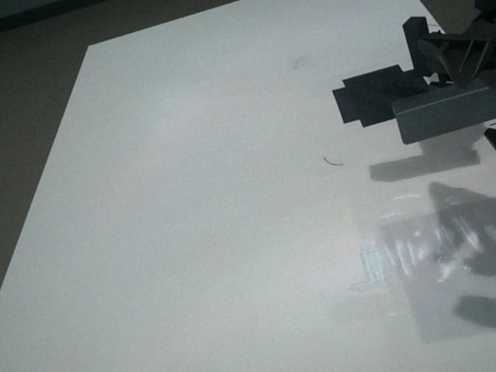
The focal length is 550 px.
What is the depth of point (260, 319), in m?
0.639
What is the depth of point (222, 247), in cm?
74.3
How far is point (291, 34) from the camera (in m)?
1.157
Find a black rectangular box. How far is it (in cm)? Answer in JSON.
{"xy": [420, 117], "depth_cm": 67.0}
